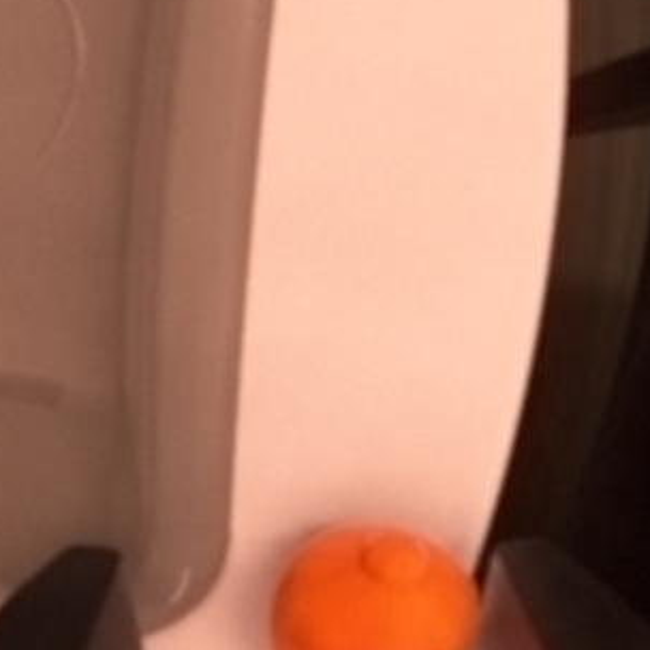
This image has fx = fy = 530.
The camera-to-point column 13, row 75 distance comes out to 11.1 cm.
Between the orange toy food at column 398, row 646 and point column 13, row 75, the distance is 14.9 cm.
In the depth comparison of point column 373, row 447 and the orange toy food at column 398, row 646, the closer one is the orange toy food at column 398, row 646.
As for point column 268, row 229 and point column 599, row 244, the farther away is point column 599, row 244.
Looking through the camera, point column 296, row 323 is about 7.9 cm away.
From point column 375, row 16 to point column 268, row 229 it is 3.6 cm.
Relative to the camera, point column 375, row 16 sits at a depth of 6.8 cm.
